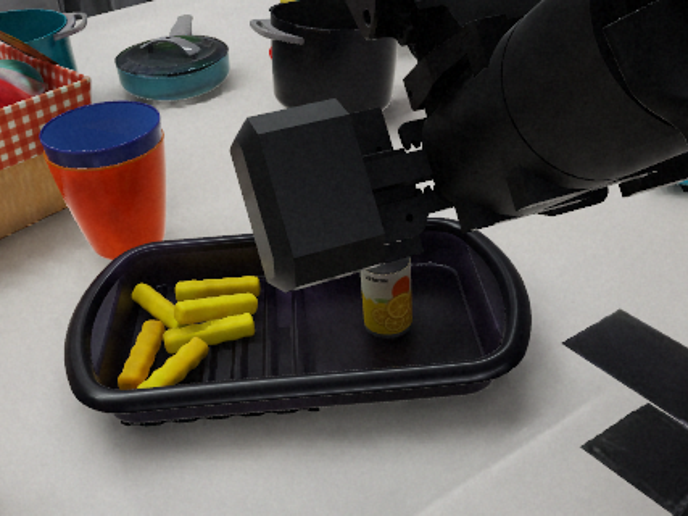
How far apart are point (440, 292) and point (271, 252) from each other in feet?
0.794

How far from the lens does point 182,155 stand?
2.217 ft

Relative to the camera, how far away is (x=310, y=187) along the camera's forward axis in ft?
0.883

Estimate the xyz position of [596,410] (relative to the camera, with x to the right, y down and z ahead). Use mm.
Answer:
(129, 78, 410)

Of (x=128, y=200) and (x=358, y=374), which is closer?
(x=358, y=374)

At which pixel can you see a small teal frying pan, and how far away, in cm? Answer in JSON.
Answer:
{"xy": [189, 87], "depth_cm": 76.0}

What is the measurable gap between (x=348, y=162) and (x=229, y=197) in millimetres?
350

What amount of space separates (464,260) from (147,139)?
0.699 feet

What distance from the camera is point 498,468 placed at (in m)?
0.382

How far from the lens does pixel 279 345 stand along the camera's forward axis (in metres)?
0.460

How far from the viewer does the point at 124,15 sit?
3.333ft

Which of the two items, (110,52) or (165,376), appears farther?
(110,52)

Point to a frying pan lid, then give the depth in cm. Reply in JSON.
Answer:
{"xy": [210, 49], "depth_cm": 80.5}

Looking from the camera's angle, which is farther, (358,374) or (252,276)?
(252,276)

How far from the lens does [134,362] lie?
17.10 inches

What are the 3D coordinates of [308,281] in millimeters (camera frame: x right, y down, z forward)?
(-12, 8, 273)

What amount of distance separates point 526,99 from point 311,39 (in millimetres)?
457

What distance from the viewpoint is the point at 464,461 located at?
0.386 meters

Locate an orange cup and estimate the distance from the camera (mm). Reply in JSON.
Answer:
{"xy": [116, 226], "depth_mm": 521}

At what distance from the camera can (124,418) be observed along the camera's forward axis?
0.411 m

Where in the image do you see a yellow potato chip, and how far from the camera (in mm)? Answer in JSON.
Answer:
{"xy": [150, 329], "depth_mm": 458}
